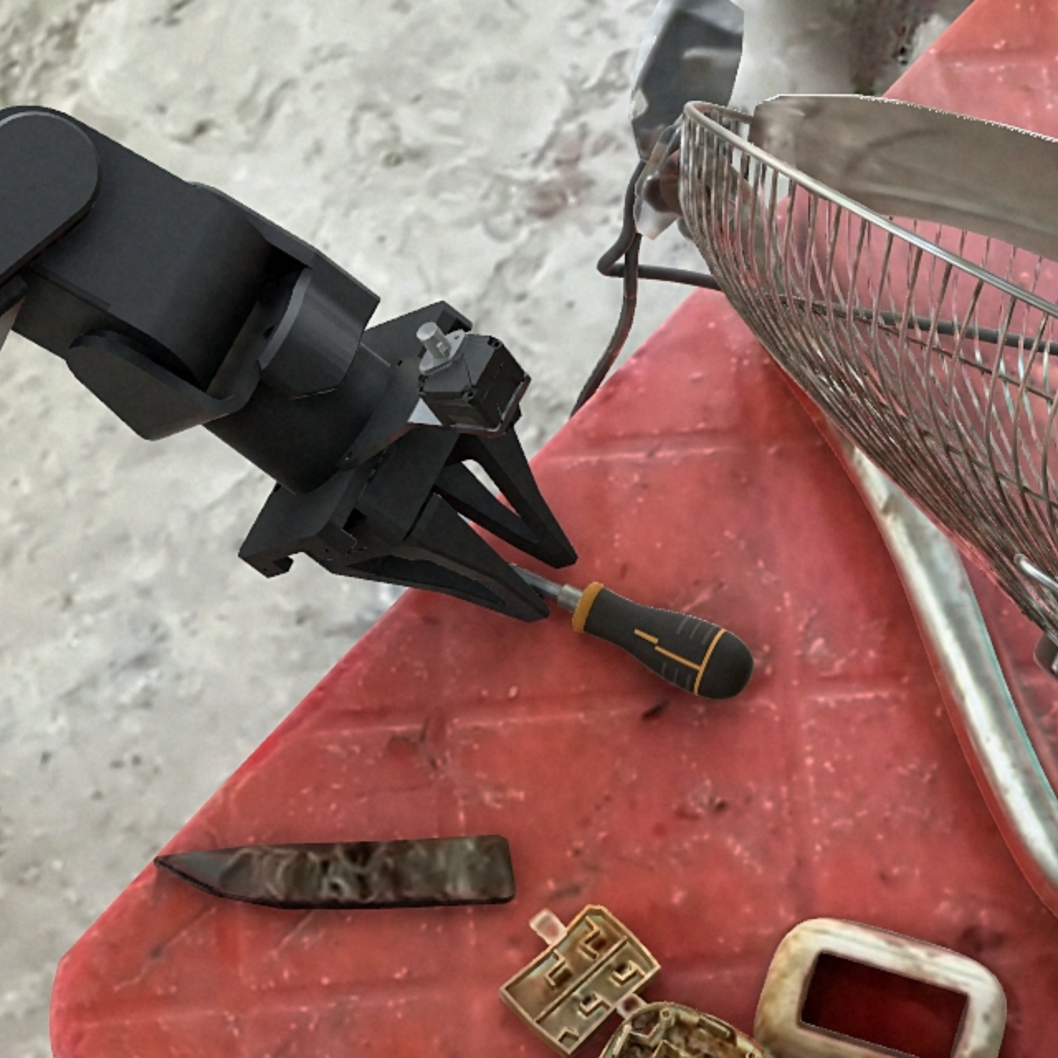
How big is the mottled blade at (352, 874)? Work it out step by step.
Actual size ≈ 11.4 cm
Opposite edges: (187, 882), (512, 868)
Apparent size = √((512 − 187)² + (882 − 868)²) = 325 px
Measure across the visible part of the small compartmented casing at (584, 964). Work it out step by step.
Actual size ≈ 5.0 cm
Opposite edges: (525, 1024), (624, 925)
Apparent size = √((624 − 525)² + (1024 − 925)²) = 140 px
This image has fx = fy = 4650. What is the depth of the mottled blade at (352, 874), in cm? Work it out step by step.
Depth = focal length × actual size / apparent size = 4650 × 11.4 / 325 = 163.1 cm
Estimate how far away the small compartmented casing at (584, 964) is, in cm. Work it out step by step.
Depth = focal length × actual size / apparent size = 4650 × 5.0 / 140 = 166.1 cm
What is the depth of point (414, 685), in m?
1.670
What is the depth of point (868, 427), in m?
1.365
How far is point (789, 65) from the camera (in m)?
2.520
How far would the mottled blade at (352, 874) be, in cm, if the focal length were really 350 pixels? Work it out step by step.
Depth = focal length × actual size / apparent size = 350 × 11.4 / 325 = 12.3 cm
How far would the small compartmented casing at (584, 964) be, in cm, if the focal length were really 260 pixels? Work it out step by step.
Depth = focal length × actual size / apparent size = 260 × 5.0 / 140 = 9.3 cm
